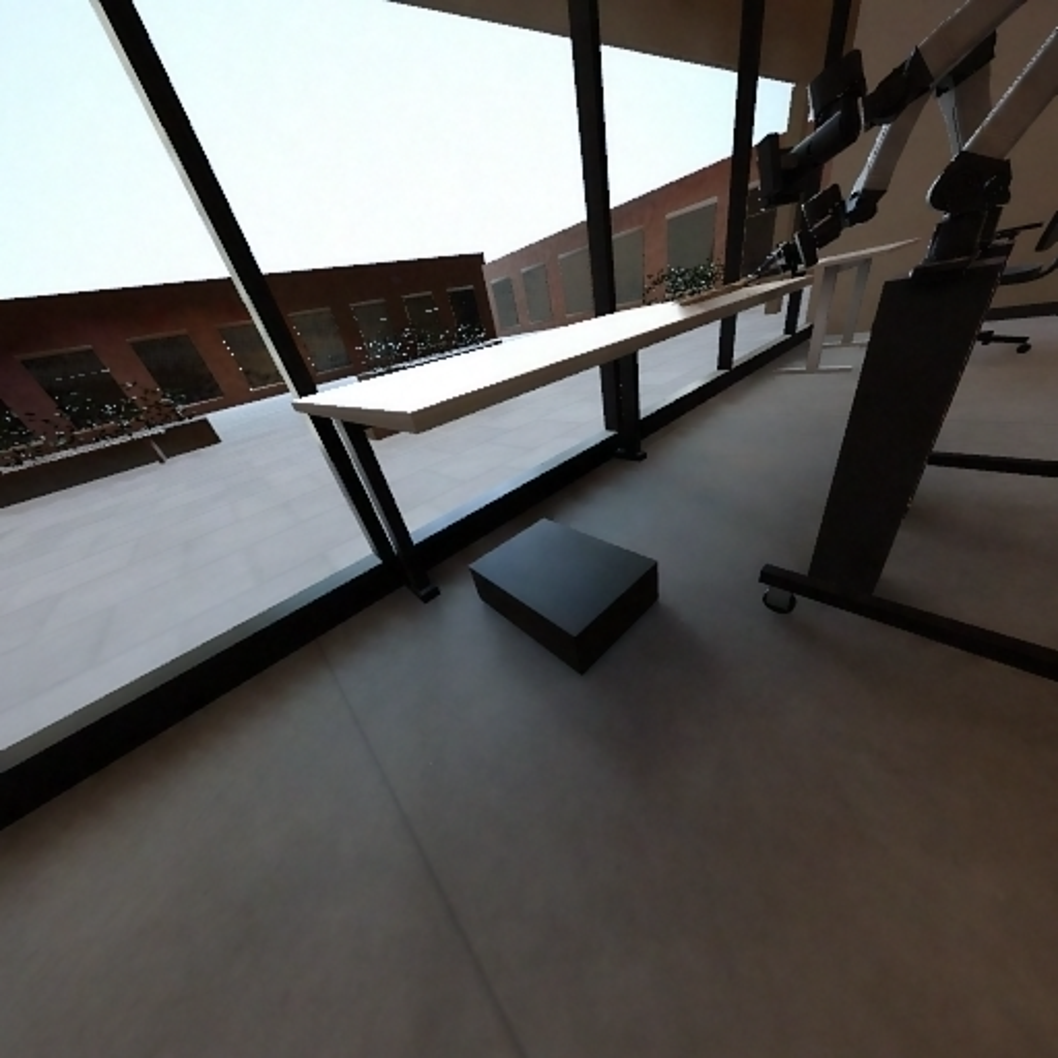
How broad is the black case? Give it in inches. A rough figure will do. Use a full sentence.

Measured across, the black case comes to 20 inches.

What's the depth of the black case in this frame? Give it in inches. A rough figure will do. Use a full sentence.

The camera depth at the black case is 37 inches.

